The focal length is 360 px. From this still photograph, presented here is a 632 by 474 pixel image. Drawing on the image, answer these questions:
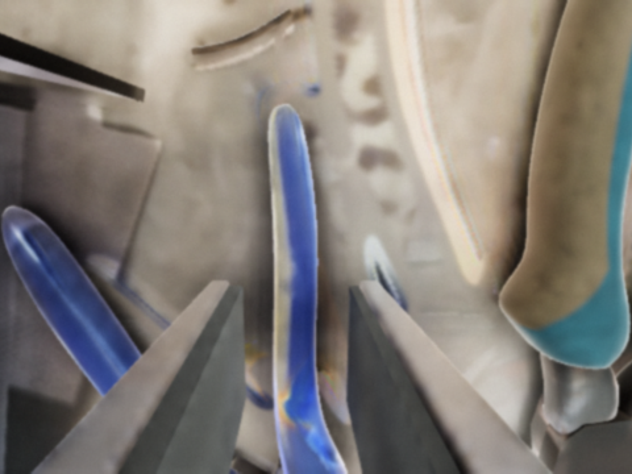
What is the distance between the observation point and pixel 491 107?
81mm

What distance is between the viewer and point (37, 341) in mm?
100

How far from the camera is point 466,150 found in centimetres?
8.3

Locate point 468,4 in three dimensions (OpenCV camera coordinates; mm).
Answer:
(32, -49, 77)

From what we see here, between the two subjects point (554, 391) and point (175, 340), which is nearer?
point (175, 340)

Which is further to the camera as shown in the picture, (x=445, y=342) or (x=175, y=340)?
(x=445, y=342)

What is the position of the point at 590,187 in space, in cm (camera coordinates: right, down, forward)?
(4.8, -0.9, 6.6)

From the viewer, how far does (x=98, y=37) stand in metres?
0.083

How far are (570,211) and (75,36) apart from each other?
0.373ft

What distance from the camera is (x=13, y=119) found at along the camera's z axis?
0.288ft

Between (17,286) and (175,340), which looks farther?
(17,286)

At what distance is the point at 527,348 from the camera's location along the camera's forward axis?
0.091m

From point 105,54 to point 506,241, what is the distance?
105 millimetres

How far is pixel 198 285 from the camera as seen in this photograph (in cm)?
9.4

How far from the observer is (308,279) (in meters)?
0.082

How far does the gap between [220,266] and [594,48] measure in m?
0.087

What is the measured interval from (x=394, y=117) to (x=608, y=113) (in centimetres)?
3.7
